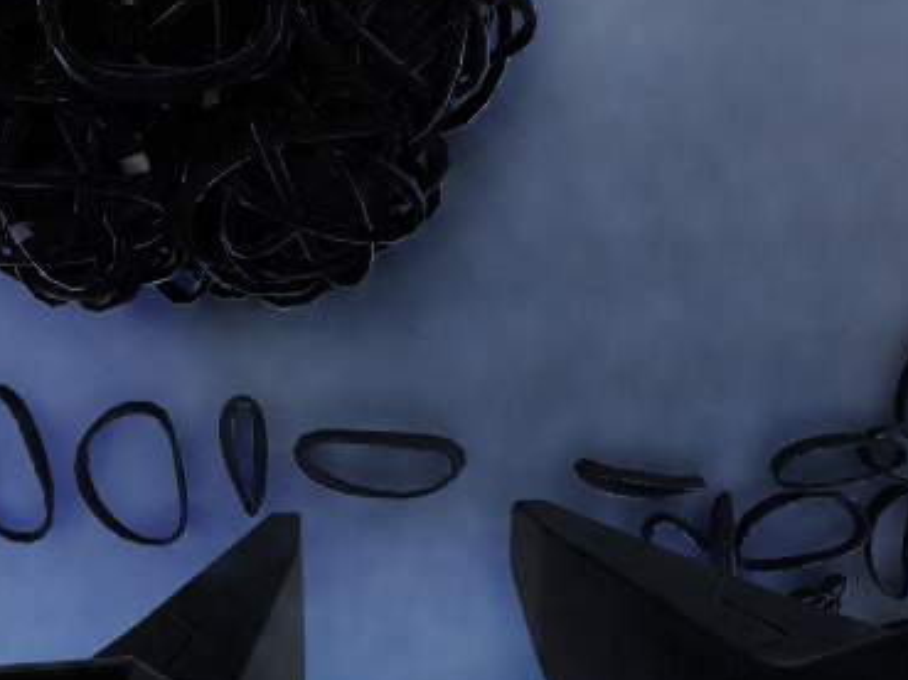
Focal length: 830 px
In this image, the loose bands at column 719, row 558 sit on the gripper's right.
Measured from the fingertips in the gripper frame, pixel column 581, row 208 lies 27 millimetres right, 44 millimetres up and 14 millimetres forward.
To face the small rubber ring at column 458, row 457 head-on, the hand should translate 9 millimetres right and 8 millimetres up.
